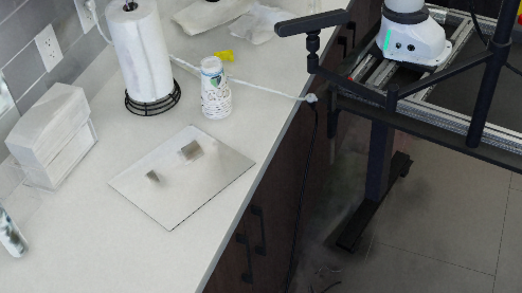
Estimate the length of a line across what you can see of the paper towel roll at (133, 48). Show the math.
Real size ≈ 13.6 cm
Endpoints: (116, 53), (165, 41)
Size in the image = sqrt((165 - 116)^2 + (53 - 41)^2) = 50 px
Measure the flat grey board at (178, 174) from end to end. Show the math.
Real size ≈ 29.8 cm
Endpoints: (138, 207), (221, 141)
Size in the image = sqrt((221 - 138)^2 + (207 - 141)^2) = 106 px
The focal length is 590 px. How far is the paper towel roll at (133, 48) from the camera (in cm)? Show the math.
Distance from the camera = focal length * real size / size in the image = 590 * 13.6 / 50 = 160.5 cm
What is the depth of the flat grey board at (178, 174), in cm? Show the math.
Distance from the camera = focal length * real size / size in the image = 590 * 29.8 / 106 = 165.9 cm
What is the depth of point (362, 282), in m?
2.230
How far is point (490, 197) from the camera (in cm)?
244.1
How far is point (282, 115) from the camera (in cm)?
167.5
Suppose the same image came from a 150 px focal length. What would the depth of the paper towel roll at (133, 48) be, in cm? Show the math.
Distance from the camera = focal length * real size / size in the image = 150 * 13.6 / 50 = 40.8 cm
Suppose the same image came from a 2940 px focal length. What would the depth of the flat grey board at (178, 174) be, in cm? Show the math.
Distance from the camera = focal length * real size / size in the image = 2940 * 29.8 / 106 = 826.5 cm
